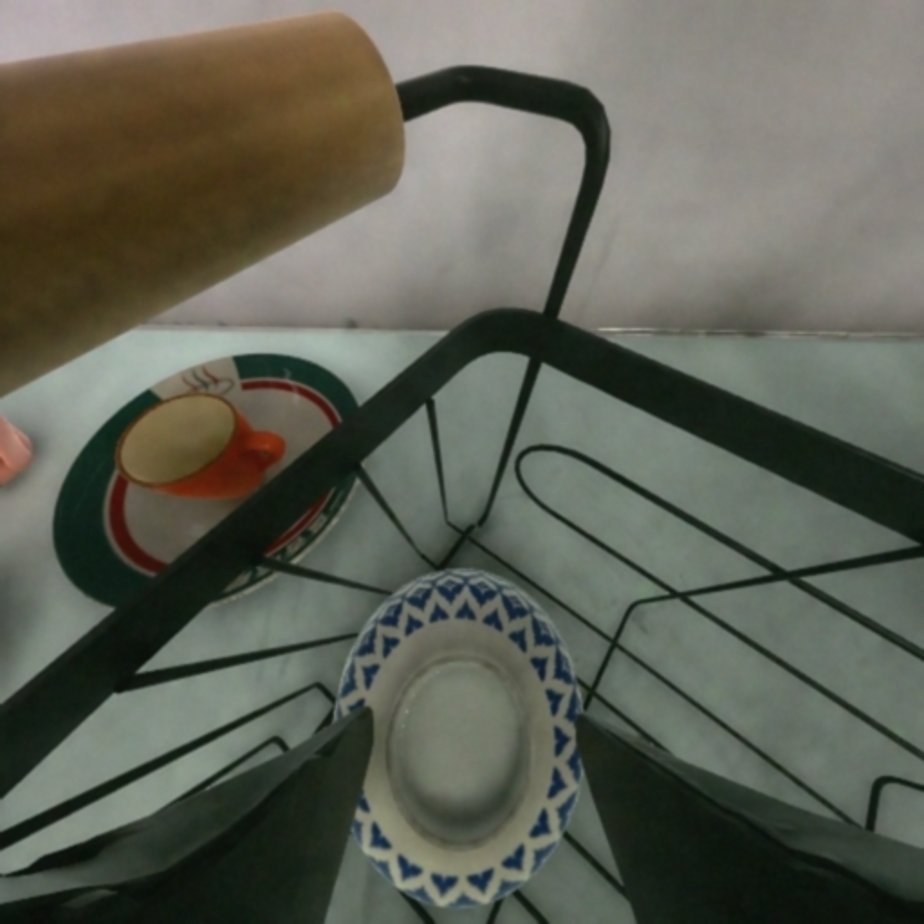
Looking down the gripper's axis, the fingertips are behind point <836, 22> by 5.3 inches.
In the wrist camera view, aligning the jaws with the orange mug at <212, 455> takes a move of 7.4 inches left and 2.2 inches up.
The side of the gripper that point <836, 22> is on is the right.
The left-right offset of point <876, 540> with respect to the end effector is 11.5 inches right.
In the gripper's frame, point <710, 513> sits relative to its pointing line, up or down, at 0.5 inches up.
